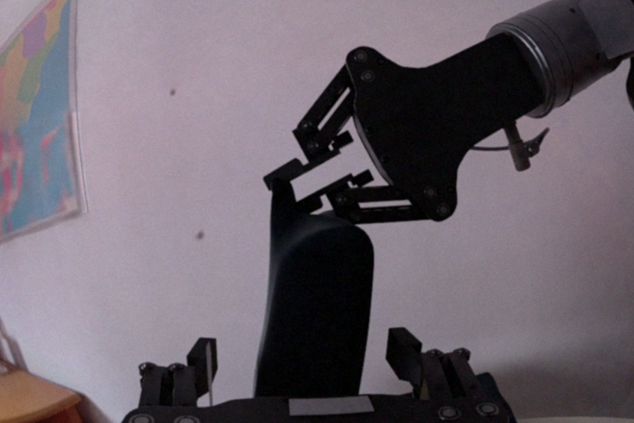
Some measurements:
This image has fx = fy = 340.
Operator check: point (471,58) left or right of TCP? Right.
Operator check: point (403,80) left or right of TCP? Right.
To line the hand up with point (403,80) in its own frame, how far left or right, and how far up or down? Right: 0.047 m; up: 0.117 m.
